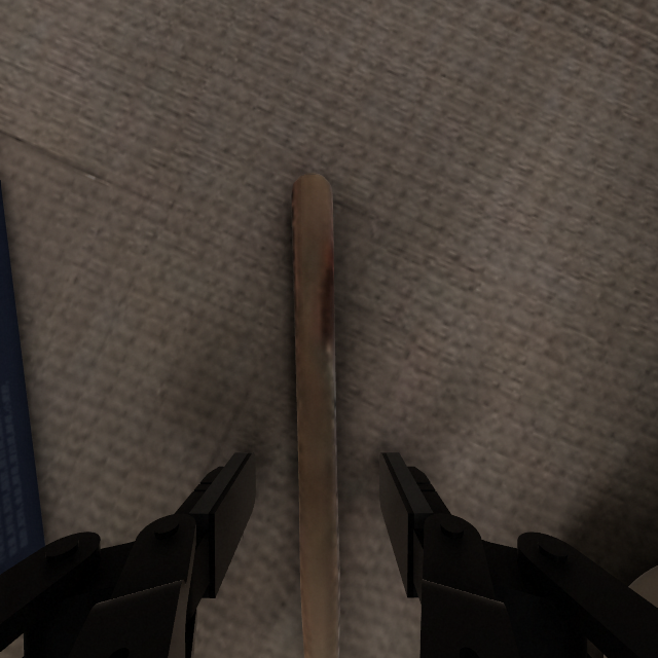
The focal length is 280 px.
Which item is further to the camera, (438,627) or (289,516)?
(289,516)

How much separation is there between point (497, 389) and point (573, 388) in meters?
0.033

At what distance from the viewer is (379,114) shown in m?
0.121

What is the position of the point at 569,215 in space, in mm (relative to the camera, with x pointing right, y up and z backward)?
(104, 49, -122)

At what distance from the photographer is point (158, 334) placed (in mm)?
123

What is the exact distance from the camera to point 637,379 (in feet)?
0.402

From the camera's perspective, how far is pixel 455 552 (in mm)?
58

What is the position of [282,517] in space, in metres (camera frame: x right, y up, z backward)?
(-0.021, -0.084, -0.124)

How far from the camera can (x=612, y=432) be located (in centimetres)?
12.3

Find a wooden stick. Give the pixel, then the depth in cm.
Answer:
[320, 408], 10.7 cm

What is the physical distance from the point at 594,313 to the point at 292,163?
14.7 centimetres

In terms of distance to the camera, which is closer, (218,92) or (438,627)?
(438,627)

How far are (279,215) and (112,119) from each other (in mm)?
83

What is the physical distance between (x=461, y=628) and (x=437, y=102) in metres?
0.165

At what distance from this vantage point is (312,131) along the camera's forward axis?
0.399ft

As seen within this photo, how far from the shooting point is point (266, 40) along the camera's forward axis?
12.1 cm

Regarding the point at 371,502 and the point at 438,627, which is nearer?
the point at 438,627

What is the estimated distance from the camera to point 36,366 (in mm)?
123
